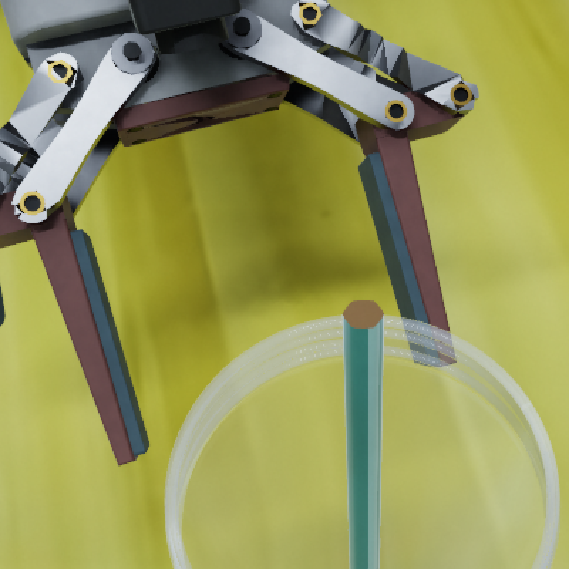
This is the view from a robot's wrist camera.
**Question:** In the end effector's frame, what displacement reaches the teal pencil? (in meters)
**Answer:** left: 0.004 m, down: 0.076 m, forward: 0.068 m

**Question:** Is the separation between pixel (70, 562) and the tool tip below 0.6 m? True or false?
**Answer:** true

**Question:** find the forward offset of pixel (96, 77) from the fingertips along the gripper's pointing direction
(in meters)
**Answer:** 0.142 m

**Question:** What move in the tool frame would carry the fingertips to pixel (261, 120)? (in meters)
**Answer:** left: 0.057 m, down: 0.069 m, forward: 0.346 m

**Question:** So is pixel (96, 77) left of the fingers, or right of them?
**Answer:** left

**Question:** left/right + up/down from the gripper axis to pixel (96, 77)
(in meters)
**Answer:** left: 0.072 m, down: 0.013 m

